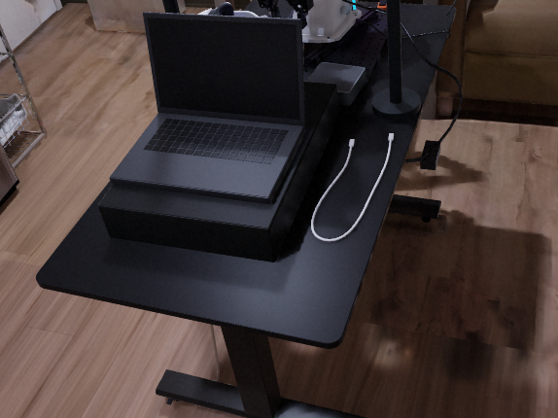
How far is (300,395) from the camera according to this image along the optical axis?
1.924 m

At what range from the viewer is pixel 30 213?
2.683 m

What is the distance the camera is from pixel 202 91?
146.2cm

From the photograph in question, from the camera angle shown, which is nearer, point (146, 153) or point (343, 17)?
point (146, 153)

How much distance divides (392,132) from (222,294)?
1.841 ft

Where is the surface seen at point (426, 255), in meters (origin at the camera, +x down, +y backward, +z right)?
(0.149, -2.249, 0.476)

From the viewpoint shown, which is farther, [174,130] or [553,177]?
[553,177]

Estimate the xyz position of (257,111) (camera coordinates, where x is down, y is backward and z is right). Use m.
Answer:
(-0.202, -1.441, -0.045)

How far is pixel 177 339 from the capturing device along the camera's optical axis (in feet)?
6.979

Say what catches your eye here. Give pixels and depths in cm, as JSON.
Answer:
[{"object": "laptop", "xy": [216, 120], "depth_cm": 147.8}]

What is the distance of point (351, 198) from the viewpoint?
4.588ft

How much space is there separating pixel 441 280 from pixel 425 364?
1.045ft

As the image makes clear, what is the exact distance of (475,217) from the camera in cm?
234.7

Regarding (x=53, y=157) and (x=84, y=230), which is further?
(x=53, y=157)

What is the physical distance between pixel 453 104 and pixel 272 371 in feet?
5.151

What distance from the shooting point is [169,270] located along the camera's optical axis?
1311mm

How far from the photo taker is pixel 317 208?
1383 mm

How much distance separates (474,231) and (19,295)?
154.2cm
